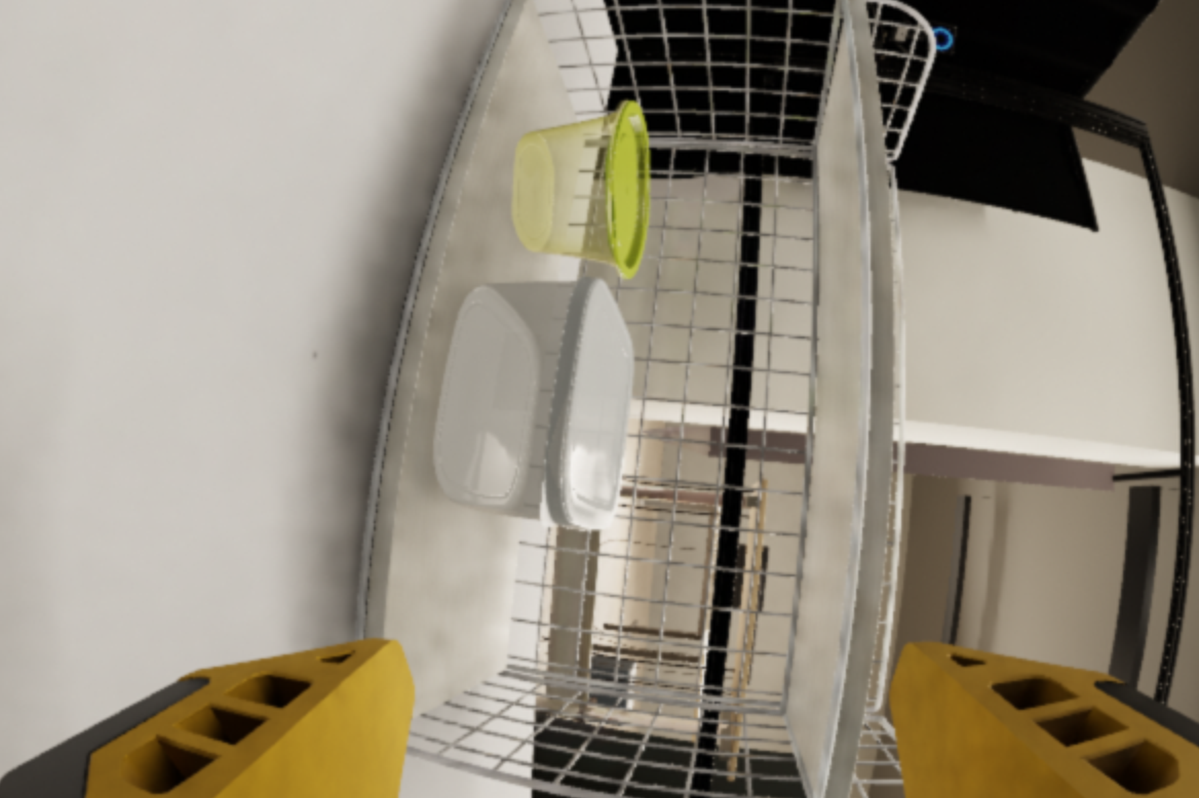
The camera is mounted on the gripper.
<question>Check the length of the translucent box @ (506, 444). [cm]</question>
<answer>Measured end to end, the translucent box @ (506, 444) is approximately 10.0 cm.</answer>
<question>Work out how far the white wire rack @ (438, 559) is from the camera's viewpoint. [cm]</question>
<answer>The distance between the camera and the white wire rack @ (438, 559) comes out to 25.0 cm.</answer>
